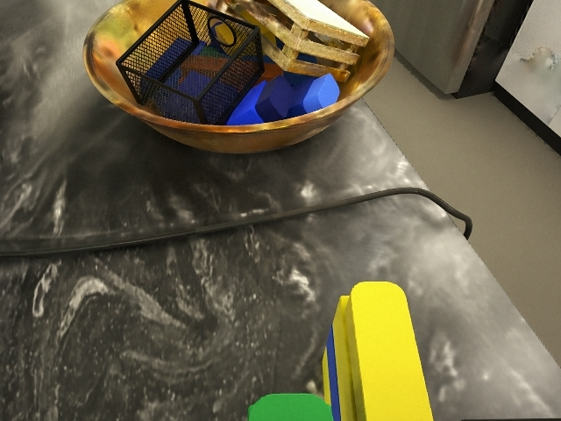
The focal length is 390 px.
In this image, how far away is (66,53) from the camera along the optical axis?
1.932 ft

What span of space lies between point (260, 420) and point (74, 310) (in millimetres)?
267

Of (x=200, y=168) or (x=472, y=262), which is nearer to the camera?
(x=472, y=262)

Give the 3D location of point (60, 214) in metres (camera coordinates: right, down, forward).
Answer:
(-0.222, 0.004, 0.396)

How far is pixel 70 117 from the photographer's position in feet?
1.62

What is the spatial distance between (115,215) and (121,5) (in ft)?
0.94

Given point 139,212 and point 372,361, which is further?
point 139,212

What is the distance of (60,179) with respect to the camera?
0.43 metres

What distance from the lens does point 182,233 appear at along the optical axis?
1.223 ft

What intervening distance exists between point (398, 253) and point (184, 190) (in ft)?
0.75

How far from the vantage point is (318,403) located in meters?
0.13

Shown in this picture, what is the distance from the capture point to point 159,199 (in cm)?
40.8

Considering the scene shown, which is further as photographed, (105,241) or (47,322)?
(105,241)

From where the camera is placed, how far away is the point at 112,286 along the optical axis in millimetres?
345

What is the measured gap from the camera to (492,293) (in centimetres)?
33.9

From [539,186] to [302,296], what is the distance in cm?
180.7

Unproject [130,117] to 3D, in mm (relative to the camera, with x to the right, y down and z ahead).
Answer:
(-190, -117, 492)
